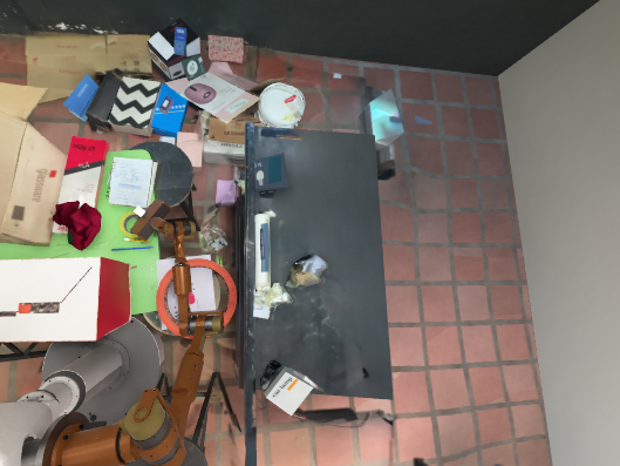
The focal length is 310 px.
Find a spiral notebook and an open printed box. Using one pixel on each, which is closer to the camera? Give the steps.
Spiral notebook: at (130, 187), depth ≈ 130.0 cm
Open printed box: at (170, 63), depth ≈ 196.7 cm
Compare the depths: 130.0 < 196.7
Closer: spiral notebook
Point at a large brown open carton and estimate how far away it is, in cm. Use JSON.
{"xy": [6, 177], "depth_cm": 96.1}
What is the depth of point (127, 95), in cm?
199.1
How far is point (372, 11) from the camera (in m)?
2.04
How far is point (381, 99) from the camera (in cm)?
217.2
